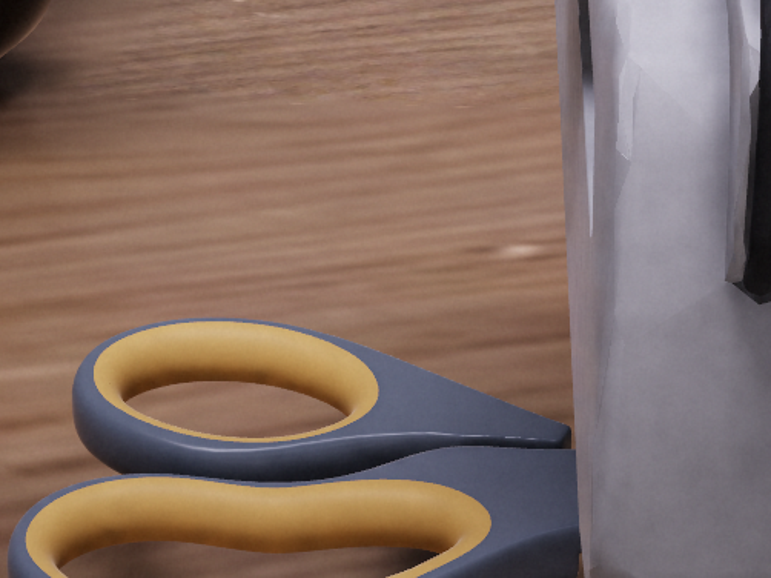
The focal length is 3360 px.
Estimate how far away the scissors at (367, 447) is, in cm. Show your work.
Physical span ≈ 7.4 cm
Edges: (84, 447), (570, 447)
Span in the image = 570 − 84 = 486 px
Distance from the camera = focal length × physical span ÷ span in the image = 3360 × 7.4 ÷ 486 = 51.2 cm
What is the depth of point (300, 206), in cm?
64.5
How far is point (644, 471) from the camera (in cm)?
38.0
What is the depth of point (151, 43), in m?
0.708
